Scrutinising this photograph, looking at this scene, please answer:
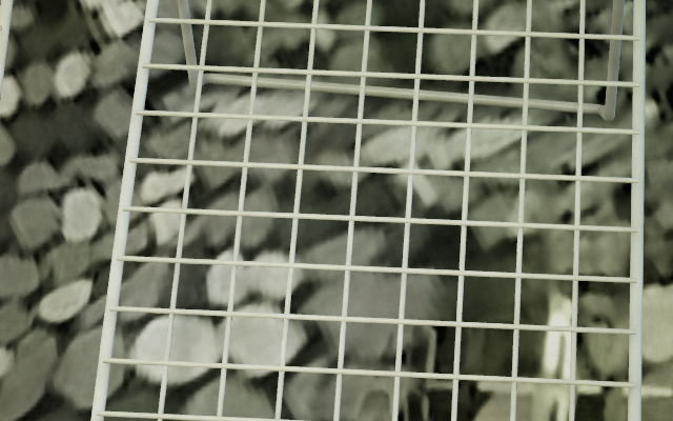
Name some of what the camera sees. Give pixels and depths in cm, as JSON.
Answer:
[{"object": "white wire rack", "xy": [143, 69], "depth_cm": 127.8}]

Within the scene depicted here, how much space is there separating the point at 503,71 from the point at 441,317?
6.46 inches

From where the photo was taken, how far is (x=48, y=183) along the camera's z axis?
1.44 m

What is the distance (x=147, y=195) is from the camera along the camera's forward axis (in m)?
1.43

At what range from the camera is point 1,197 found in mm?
1436

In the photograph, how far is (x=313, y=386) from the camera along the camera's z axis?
4.430ft

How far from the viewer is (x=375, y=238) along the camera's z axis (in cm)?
140.1

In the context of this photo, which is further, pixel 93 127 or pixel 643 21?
pixel 93 127

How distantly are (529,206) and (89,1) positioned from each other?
281 mm

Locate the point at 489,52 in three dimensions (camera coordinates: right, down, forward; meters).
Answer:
(0.087, -0.090, 1.463)

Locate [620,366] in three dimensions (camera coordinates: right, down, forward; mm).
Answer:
(151, 83, 1361)

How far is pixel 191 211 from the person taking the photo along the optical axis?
4.053ft

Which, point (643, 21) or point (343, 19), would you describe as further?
point (343, 19)

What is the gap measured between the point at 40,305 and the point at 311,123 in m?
0.18

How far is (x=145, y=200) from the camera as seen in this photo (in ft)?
4.68

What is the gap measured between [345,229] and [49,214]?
0.547 feet

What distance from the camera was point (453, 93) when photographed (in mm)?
1453
